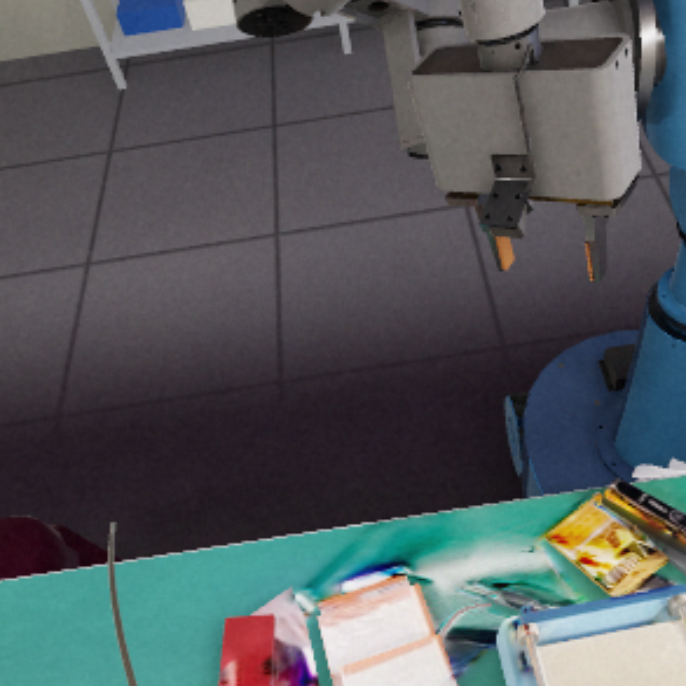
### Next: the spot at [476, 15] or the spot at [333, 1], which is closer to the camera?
spot at [476, 15]

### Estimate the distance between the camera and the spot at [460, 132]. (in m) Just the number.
0.501

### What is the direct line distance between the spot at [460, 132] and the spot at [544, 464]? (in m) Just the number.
1.056

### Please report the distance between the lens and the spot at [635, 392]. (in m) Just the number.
1.277

